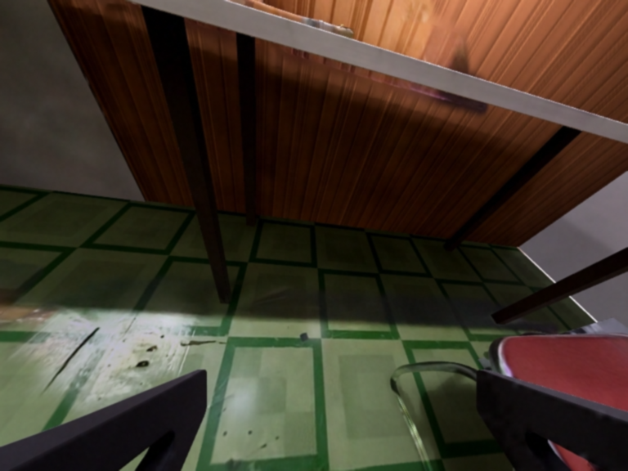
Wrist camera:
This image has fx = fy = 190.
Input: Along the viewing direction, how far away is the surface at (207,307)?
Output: 0.641 m
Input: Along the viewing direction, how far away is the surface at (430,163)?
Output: 0.855 m
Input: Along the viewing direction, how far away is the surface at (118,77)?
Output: 0.601 m
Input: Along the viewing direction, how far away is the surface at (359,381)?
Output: 0.579 m
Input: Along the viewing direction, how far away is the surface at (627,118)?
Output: 0.764 m
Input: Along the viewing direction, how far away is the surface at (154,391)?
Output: 0.045 m
